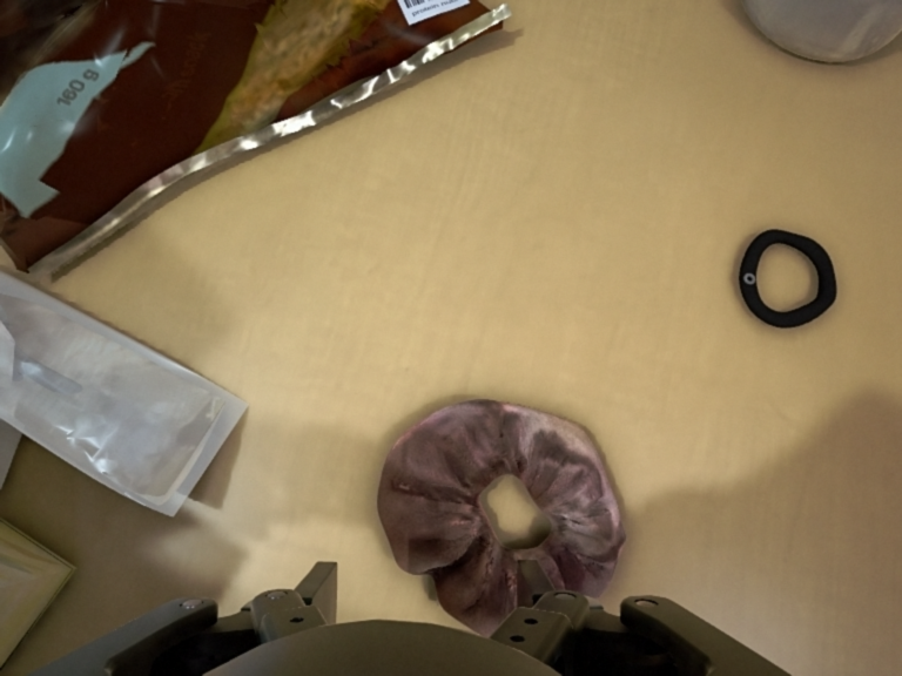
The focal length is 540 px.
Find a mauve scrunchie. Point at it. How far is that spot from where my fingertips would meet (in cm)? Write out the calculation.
Where the fingertips would meet: pixel (428, 588), depth ≈ 18.5 cm
Mauve scrunchie: pixel (484, 433), depth ≈ 24.3 cm
Ahead = object depth - fingertip depth = 24.3 - 18.5 = 5.8 cm
Right of the fingertips ≈ 2.2 cm
Down from the fingertips ≈ -4.3 cm
Straight-line distance = sqrt(ahead^2 + right^2 + down^2) = sqrt(5.8^2 + 2.2^2 + (-4.3)^2) = 7.5 cm
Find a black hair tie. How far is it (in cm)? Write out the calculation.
Pixel: (749, 286)
Edge pixels: (740, 267), (836, 294)
Size in the image = sqrt((836 - 740)^2 + (294 - 267)^2) = 100 px
Actual size ≈ 4.9 cm
Distance = focal length * actual size / size in the image = 540 * 4.9 / 100 = 26.5 cm
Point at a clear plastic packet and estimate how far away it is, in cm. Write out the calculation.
Pixel: (64, 355)
Edge pixels: (59, 456), (125, 335)
Size in the image = sqrt((125 - 59)^2 + (456 - 335)^2) = 138 px
Actual size ≈ 5.9 cm
Distance = focal length * actual size / size in the image = 540 * 5.9 / 138 = 23.1 cm
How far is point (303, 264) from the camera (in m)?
0.277
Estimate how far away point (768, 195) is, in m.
0.300
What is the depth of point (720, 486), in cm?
25.8
